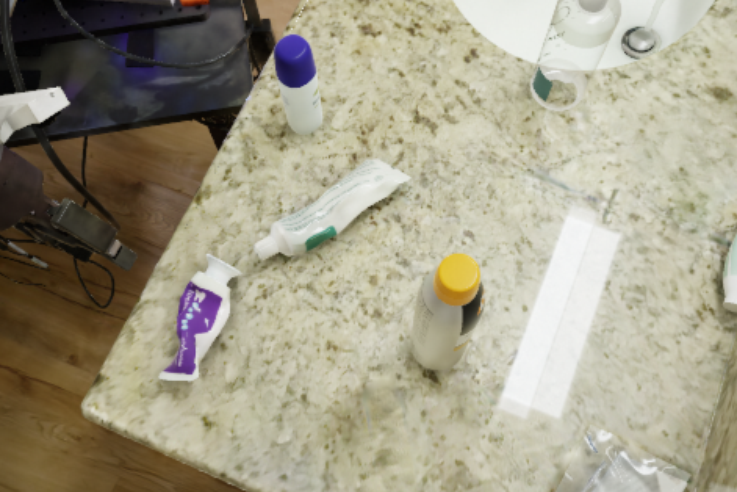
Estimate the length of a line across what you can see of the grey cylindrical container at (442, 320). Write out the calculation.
Physical size ≈ 4.9 cm
Opposite edges: (414, 313), (475, 330)
Apparent size = √((475 − 414)² + (330 − 313)²) = 63 px
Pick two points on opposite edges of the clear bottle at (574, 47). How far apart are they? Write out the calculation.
Physical size ≈ 5.7 cm
Opposite edges: (545, 37), (602, 57)
Apparent size = √((602 − 545)² + (57 − 37)²) = 60 px
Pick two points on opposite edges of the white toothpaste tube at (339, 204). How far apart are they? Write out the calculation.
Physical size ≈ 14.6 cm
Opposite edges: (278, 246), (395, 167)
Apparent size = √((395 − 278)² + (246 − 167)²) = 141 px
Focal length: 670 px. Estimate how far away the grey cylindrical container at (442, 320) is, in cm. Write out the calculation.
Depth = focal length × physical size ÷ apparent size = 670 × 4.9 ÷ 63 = 52.1 cm
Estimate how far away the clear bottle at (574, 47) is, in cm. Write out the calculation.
Depth = focal length × physical size ÷ apparent size = 670 × 5.7 ÷ 60 = 63.6 cm
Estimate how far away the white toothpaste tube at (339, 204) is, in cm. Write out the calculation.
Depth = focal length × physical size ÷ apparent size = 670 × 14.6 ÷ 141 = 69.4 cm
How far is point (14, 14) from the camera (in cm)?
87.6
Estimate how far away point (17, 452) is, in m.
1.43
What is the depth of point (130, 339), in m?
0.64
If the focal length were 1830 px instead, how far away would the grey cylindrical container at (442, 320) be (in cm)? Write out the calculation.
Depth = focal length × physical size ÷ apparent size = 1830 × 4.9 ÷ 63 = 142.3 cm
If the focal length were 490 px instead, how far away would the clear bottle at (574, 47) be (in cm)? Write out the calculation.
Depth = focal length × physical size ÷ apparent size = 490 × 5.7 ÷ 60 = 46.5 cm
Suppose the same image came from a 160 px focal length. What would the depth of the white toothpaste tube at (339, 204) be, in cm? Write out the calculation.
Depth = focal length × physical size ÷ apparent size = 160 × 14.6 ÷ 141 = 16.6 cm
